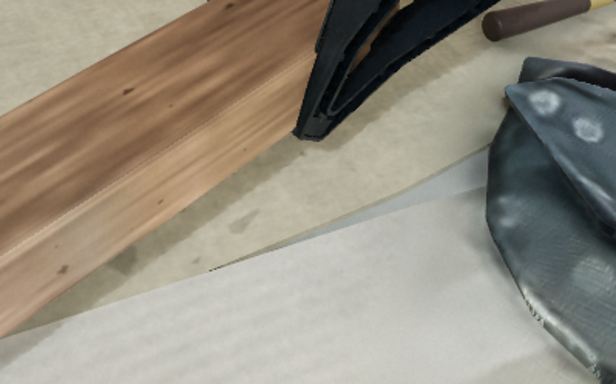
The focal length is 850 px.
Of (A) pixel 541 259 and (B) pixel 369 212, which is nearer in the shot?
(A) pixel 541 259

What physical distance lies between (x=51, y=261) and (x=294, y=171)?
0.112m

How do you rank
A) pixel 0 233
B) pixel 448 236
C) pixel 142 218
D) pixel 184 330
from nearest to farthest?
pixel 0 233 < pixel 142 218 < pixel 184 330 < pixel 448 236

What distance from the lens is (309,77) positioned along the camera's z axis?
9.62 inches

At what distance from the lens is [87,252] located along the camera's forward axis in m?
0.213

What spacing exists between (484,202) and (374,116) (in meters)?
0.056

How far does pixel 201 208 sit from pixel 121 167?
0.077 metres

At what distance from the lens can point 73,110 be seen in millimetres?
221

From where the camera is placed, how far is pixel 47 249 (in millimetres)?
201

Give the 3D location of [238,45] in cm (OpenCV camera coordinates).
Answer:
(-2.0, -4.1, 23.9)

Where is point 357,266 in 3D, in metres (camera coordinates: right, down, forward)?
(0.016, 0.024, 0.270)

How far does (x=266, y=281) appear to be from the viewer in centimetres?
26.4

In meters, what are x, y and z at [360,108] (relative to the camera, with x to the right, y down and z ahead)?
(0.020, -0.032, 0.323)

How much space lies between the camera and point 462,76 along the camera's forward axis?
340mm

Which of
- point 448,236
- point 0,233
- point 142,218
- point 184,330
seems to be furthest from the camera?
point 448,236

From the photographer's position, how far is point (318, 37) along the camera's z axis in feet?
0.779

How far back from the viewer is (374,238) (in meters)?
0.278

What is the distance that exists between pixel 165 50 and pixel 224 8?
0.025 meters

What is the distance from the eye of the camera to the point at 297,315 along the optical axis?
25.6 cm

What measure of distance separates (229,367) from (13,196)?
0.079m

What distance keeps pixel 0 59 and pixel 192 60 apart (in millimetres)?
131
